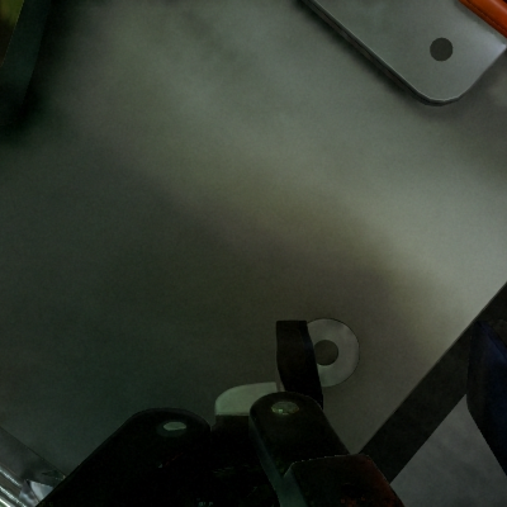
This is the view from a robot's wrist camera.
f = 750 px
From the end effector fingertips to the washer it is 4.0 centimetres.
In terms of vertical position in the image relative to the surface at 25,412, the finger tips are further up.
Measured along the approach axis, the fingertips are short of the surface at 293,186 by 4.9 centimetres.
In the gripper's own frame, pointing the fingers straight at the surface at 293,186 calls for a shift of 1.8 centimetres to the left and 2.9 centimetres up.
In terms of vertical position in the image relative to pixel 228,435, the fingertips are further up.
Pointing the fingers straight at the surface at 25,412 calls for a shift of 9.4 centimetres to the left and 3.4 centimetres down.
